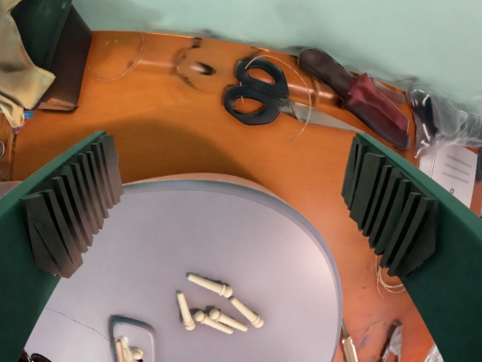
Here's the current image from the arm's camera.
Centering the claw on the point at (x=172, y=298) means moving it 4.2 centimeters to the left and 10.8 centimeters down.
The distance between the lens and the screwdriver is 23.5 centimeters.
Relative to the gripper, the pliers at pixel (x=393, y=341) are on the right.
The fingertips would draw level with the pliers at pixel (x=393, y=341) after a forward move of 3.3 centimeters.
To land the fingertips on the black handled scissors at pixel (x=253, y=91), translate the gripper 1.9 centimeters to the right, 0.0 centimeters up and 16.2 centimeters forward.
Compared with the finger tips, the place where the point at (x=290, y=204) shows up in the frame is lower.
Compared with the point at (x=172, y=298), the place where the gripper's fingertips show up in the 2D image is higher.
